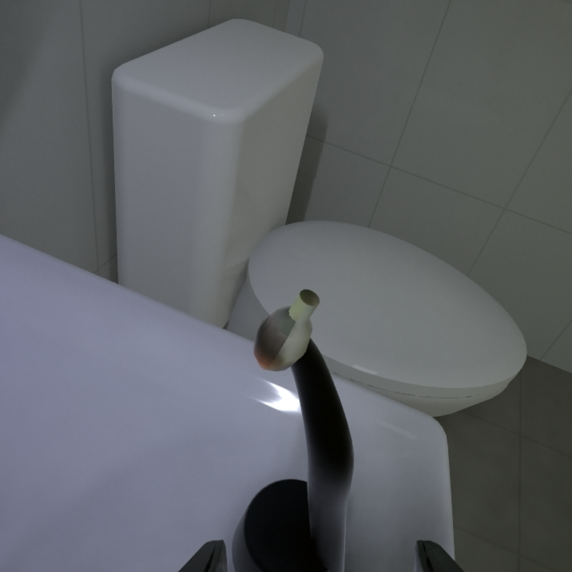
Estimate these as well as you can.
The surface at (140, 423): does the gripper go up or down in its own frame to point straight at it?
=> In the gripper's own frame, the vertical direction toward the surface at (140, 423) is down.
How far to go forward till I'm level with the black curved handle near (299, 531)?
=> Around 0.093 metres forward.
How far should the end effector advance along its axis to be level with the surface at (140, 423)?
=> About 0.144 metres along the axis.
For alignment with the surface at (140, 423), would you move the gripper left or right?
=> Should be left.
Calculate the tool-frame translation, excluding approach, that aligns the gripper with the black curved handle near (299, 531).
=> It's 0.007 metres left and 0.072 metres down in the gripper's frame.
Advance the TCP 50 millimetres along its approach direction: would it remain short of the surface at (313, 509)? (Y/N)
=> Y
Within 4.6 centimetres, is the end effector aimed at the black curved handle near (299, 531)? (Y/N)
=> N
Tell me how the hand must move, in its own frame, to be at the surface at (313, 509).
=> The TCP reaches the surface at (313, 509) after a tool-frame translation of 0.001 metres left, 0.042 metres down and 0.069 metres forward.
